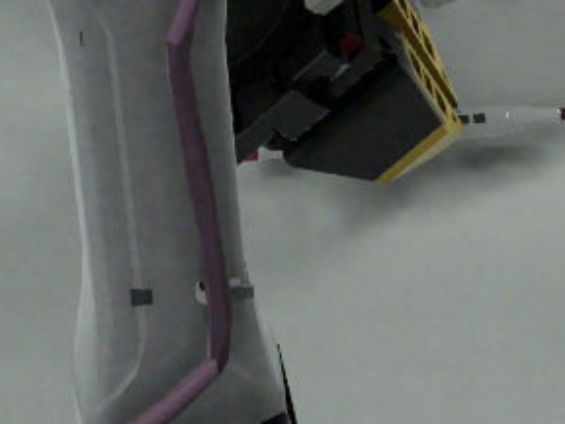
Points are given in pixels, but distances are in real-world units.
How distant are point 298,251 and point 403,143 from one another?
0.196ft

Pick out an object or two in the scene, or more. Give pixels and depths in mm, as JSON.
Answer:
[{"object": "white marker", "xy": [511, 116], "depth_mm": 1576}]

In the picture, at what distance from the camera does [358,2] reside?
4.946 ft

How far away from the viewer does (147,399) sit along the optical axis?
1264 mm

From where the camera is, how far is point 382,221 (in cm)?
156.9

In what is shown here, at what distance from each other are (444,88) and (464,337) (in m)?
0.102

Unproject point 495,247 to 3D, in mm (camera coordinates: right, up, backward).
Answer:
(79, -13, -1558)

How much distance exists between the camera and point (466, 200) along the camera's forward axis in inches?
62.01

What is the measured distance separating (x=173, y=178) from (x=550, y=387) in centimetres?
32.1

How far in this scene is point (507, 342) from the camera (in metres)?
1.526

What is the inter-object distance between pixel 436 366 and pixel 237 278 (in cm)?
28.8

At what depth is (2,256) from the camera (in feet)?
5.136

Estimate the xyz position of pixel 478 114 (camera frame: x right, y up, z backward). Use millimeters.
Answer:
(73, 37, -1575)

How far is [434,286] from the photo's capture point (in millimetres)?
1546

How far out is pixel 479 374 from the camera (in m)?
1.517
